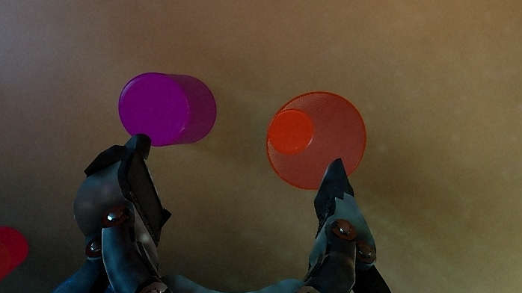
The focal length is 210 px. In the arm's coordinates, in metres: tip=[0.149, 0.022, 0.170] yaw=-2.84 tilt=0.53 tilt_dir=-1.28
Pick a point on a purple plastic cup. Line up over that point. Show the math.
Purple plastic cup: pixel (177, 117)
Going straight down, the gripper lands at: (239, 135)
Error right in the picture ≈ -0.047 m
Error up in the picture ≈ 0.023 m
Picture right, in the arm's axes = (cos(yaw), sin(yaw)) = (cos(-2.84), sin(-2.84)) = (-0.955, -0.297)
Picture up, in the arm's axes = (-sin(yaw), cos(yaw)) = (0.297, -0.955)
Move = error right × picture right + error up × picture up = -0.047 × (-0.955, -0.297) + 0.023 × (0.297, -0.955) = (0.052, -0.008) m
Goal = tip + move = (0.149, 0.022) + (0.052, -0.008) = (0.201, 0.014) m
Distance to move = √(0.052² + (-0.008)²) = 0.053 m
Lined up before moving (within 0.02 m)? 0.053 ≥ 0.02, so no
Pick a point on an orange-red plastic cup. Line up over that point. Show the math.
Orange-red plastic cup: pixel (303, 129)
Going straight down, the gripper lands at: (239, 135)
Error right in the picture ≈ 0.073 m
Error up in the picture ≈ 0.010 m
Picture right, in the arm's axes = (cos(yaw), sin(yaw)) = (cos(-2.84), sin(-2.84)) = (-0.955, -0.297)
Picture up, in the arm's axes = (-sin(yaw), cos(yaw)) = (0.297, -0.955)
Move = error right × picture right + error up × picture up = 0.073 × (-0.955, -0.297) + 0.010 × (0.297, -0.955) = (-0.067, -0.031) m
Goal = tip + move = (0.149, 0.022) + (-0.067, -0.031) = (0.082, -0.009) m
Distance to move = √((-0.067)² + (-0.031)²) = 0.074 m
Lined up before moving (within 0.02 m)? 0.074 ≥ 0.02, so no
